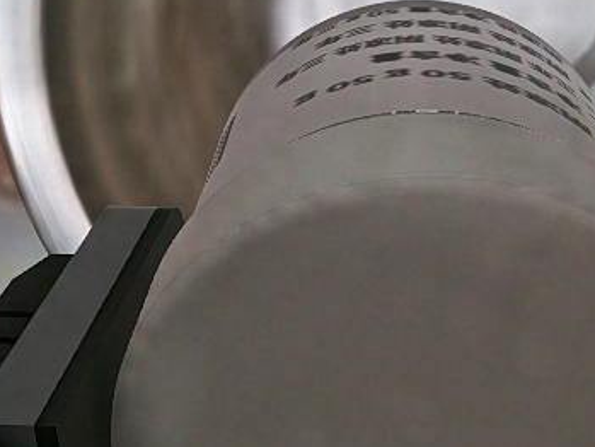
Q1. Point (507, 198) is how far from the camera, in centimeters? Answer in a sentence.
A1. The estimated depth of point (507, 198) from the camera is 8.0 cm.

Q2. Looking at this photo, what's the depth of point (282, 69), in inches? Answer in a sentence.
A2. Seen from the camera, point (282, 69) lies at a depth of 4.6 in.

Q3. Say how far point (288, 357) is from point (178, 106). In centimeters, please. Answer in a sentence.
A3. Going straight from point (288, 357) to point (178, 106) covers 8.7 cm.

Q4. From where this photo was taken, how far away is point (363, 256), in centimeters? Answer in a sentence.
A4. Relative to the camera, point (363, 256) sits at a depth of 8.3 cm.

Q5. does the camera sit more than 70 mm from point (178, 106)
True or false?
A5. True

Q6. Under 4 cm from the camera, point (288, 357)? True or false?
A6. False

